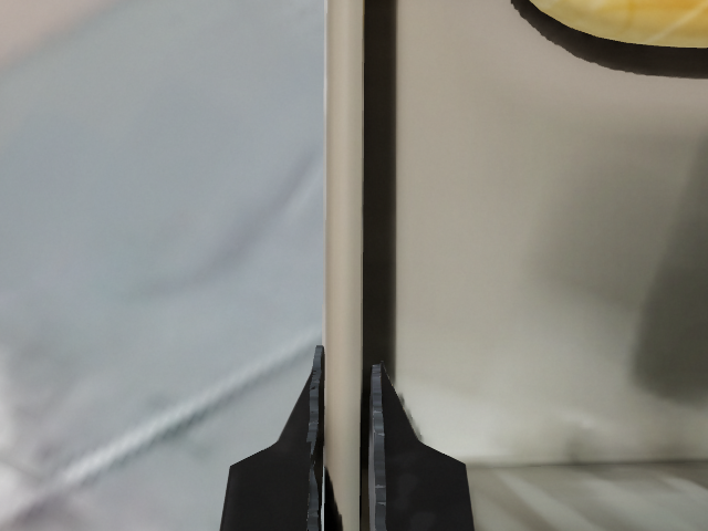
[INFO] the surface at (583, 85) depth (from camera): 0.19 m
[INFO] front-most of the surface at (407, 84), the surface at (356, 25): the surface at (356, 25)
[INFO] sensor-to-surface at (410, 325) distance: 0.19 m
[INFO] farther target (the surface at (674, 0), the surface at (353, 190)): the surface at (674, 0)
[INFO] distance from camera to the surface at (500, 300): 0.19 m
